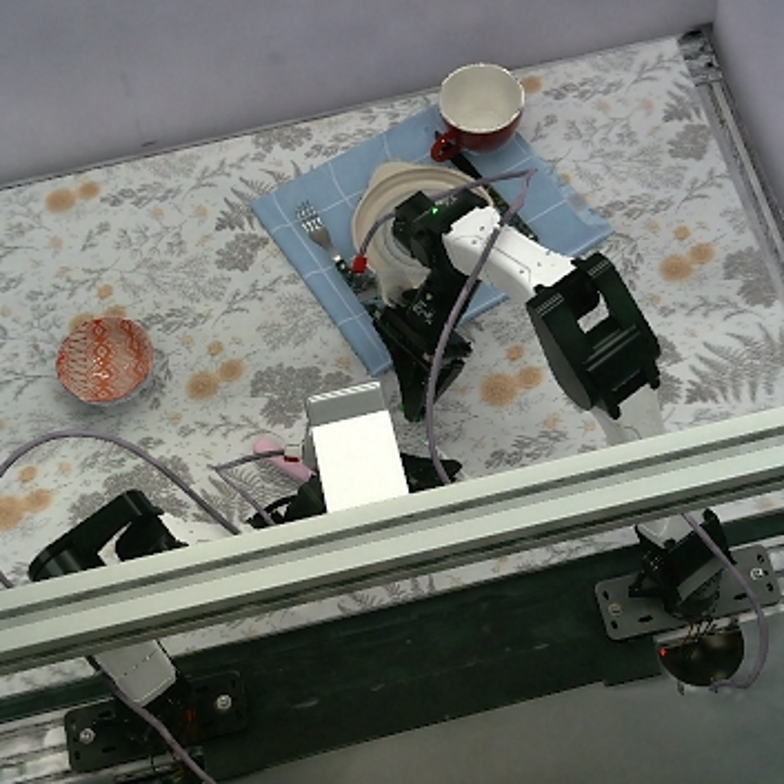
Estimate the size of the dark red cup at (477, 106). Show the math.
Actual size ≈ 12.3 cm
Opposite edges: (477, 64), (477, 155)
Size in pixels = 155 - 64 = 91 px
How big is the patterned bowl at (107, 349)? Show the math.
Actual size ≈ 11.0 cm
Opposite edges: (62, 345), (148, 374)
Size in pixels = sqrt((148 - 62)^2 + (374 - 345)^2) = 91 px
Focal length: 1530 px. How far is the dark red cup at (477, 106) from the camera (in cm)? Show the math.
Depth = focal length * actual size / size in pixels = 1530 * 12.3 / 91 = 206.8 cm
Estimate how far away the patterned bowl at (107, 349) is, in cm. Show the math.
Depth = focal length * actual size / size in pixels = 1530 * 11.0 / 91 = 184.9 cm
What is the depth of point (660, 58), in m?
2.090
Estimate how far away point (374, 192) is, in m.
1.985
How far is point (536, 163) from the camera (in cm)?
201.9
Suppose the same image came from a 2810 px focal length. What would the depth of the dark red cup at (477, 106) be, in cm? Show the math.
Depth = focal length * actual size / size in pixels = 2810 * 12.3 / 91 = 379.8 cm
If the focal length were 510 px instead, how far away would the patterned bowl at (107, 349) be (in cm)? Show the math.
Depth = focal length * actual size / size in pixels = 510 * 11.0 / 91 = 61.6 cm
